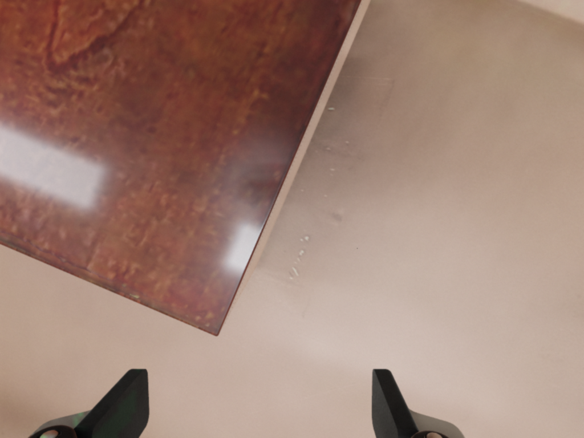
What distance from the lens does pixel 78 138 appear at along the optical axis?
24.0cm

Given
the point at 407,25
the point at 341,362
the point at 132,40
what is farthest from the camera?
the point at 341,362

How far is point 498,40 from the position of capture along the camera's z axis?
1.402 feet

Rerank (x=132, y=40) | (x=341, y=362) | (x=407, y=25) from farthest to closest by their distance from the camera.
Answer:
(x=341, y=362)
(x=407, y=25)
(x=132, y=40)

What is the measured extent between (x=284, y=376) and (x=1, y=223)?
34.2 cm

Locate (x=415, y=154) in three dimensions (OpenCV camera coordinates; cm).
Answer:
(14.2, -7.4, 44.1)

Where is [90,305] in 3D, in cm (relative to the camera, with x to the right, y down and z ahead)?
(-24.6, 10.6, 46.7)

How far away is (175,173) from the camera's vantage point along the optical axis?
24.0 cm

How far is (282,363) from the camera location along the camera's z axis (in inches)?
18.41

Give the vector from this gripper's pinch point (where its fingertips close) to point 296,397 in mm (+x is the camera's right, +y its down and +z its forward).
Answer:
(18, 155, 317)

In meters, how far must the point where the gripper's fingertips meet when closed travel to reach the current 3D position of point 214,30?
0.20

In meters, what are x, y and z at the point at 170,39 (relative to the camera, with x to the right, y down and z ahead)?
(-0.074, -0.109, 0.233)

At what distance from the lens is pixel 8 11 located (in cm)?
23.4

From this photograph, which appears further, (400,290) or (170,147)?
(400,290)

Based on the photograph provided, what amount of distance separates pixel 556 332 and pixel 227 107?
0.46 metres

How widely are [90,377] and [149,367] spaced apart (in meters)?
0.07

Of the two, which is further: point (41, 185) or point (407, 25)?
point (407, 25)

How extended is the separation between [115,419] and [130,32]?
21.4cm

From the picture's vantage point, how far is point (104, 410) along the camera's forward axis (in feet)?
0.37

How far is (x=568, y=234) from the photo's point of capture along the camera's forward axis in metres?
0.45

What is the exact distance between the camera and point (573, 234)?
44.5cm

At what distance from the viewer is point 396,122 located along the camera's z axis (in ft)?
1.44

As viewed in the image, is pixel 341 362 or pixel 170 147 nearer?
pixel 170 147

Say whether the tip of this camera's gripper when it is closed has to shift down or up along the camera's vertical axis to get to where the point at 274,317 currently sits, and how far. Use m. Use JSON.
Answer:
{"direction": "down", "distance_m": 0.055}

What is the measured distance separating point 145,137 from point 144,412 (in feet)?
0.53

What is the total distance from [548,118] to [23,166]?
0.51 meters

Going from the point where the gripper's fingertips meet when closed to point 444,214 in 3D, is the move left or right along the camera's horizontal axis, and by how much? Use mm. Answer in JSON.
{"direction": "right", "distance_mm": 190}
